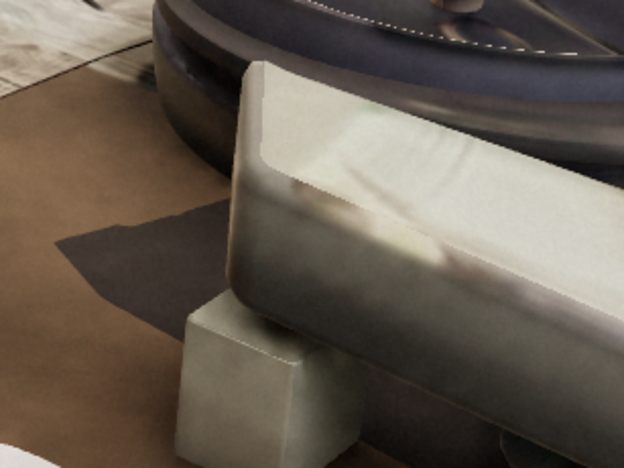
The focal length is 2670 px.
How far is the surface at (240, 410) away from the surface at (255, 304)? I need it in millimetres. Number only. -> 23
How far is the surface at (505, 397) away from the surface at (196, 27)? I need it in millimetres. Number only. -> 166
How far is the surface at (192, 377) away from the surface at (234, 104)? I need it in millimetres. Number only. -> 113
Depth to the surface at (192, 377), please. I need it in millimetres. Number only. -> 502
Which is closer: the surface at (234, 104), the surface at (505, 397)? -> surface at (505, 397)
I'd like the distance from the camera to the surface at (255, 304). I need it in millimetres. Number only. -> 488
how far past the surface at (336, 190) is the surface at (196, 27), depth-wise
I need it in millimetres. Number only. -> 124
